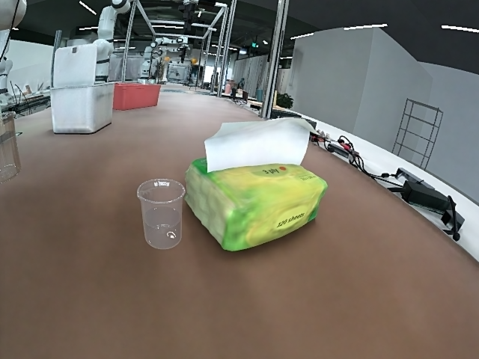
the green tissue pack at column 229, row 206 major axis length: 0.14 meters
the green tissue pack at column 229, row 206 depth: 0.16 meters
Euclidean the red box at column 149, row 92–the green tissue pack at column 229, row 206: 0.87 meters
